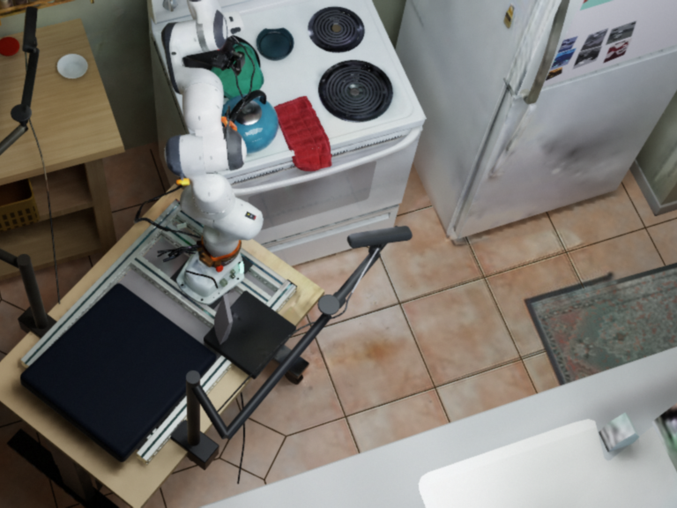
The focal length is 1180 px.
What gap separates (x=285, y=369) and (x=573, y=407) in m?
0.903

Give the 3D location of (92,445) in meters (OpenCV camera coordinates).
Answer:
(-0.724, 0.565, 3.451)

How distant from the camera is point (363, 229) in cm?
450.0

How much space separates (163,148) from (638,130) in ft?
5.845

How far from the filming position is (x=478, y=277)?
465.2 centimetres

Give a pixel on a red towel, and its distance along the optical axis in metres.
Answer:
(307,126), 3.810 metres

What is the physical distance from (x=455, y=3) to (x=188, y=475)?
189.4 cm

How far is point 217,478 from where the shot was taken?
13.815ft

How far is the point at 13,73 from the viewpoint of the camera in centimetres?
381.0

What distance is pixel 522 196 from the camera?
174.54 inches

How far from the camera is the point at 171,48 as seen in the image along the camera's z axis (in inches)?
128.23

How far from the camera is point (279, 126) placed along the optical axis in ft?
12.500

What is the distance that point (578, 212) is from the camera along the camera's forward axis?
482.1 centimetres

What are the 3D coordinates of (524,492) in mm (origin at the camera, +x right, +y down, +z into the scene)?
(520, 669, 3310)

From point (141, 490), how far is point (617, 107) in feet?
6.673

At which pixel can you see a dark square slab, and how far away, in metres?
[112,347], 3.502 metres

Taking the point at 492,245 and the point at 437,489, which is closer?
the point at 437,489

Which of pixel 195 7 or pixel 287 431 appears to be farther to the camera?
pixel 287 431

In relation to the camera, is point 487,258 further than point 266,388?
Yes

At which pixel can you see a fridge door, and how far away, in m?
[592, 130], 4.136 m
